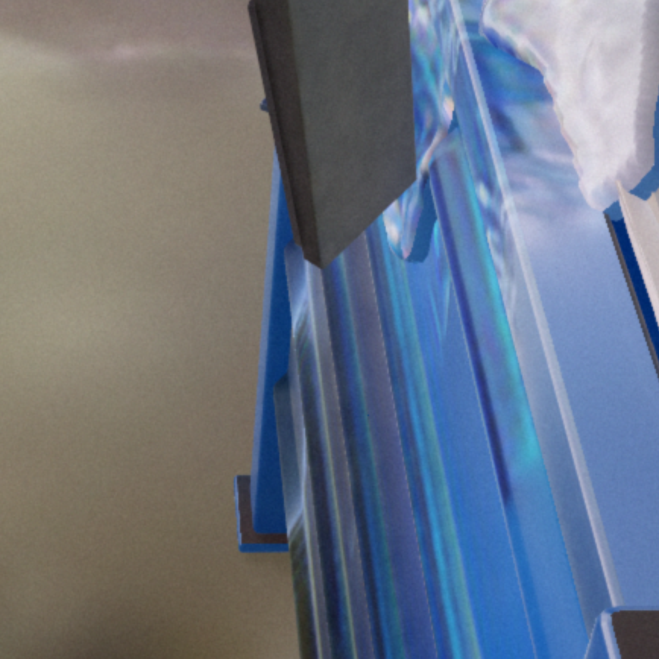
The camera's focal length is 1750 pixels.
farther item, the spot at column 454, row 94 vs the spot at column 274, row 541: the spot at column 274, row 541
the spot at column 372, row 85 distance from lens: 254 millimetres
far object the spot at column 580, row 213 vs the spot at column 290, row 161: the spot at column 580, row 213
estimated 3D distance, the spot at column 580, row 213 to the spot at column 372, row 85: 279 millimetres
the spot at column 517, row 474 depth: 517 millimetres
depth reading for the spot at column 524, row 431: 523 millimetres
